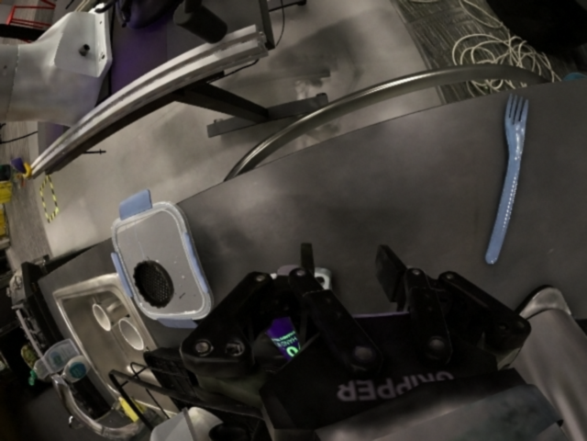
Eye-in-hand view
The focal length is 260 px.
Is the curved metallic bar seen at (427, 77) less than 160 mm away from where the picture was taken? No.
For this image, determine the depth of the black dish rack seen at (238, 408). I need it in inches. About 7.7 in.
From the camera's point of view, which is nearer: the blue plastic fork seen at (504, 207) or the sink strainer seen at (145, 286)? The blue plastic fork.
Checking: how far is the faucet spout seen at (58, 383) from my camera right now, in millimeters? About 308 mm.
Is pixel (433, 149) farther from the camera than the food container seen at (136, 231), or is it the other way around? The food container seen at (136, 231).
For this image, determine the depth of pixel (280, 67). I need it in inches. About 40.8 in.
